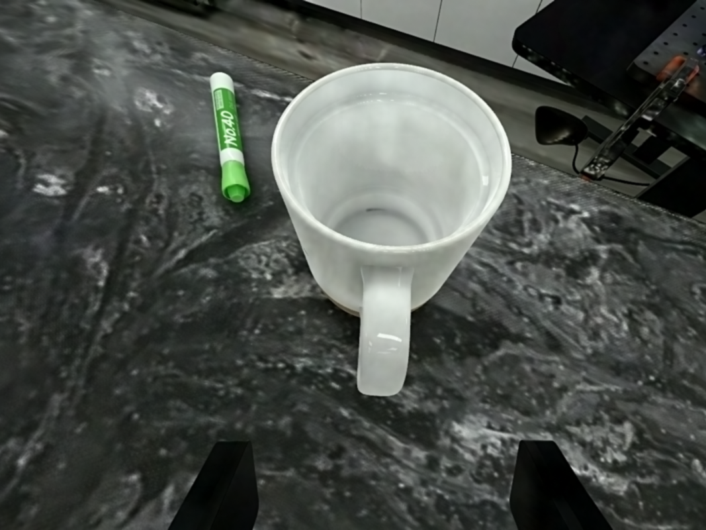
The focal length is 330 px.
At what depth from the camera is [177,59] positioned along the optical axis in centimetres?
30.8

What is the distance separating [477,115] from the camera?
129 mm

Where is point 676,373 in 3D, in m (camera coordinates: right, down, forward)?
(0.196, 0.066, 0.190)

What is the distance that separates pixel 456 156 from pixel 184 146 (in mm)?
222

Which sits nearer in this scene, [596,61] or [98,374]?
[98,374]

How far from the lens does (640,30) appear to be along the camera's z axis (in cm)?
41.4

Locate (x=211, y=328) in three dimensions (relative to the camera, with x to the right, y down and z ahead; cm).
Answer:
(-8.9, 4.0, 21.0)

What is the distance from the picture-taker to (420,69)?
0.439ft

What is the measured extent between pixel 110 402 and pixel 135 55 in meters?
0.302

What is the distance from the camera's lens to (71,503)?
0.579 feet

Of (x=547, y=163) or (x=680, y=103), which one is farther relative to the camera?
(x=547, y=163)

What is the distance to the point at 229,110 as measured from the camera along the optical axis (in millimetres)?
260

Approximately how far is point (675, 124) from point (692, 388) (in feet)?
1.064

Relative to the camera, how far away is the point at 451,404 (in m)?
0.188

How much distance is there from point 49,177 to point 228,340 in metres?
0.198

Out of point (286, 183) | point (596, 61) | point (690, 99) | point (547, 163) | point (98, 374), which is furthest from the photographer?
point (547, 163)

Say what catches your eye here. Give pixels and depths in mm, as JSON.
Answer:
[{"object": "green pen", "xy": [234, 145], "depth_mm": 246}, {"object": "white mug", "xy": [358, 138], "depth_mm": 163}]

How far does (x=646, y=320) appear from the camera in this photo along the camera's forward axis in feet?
0.666
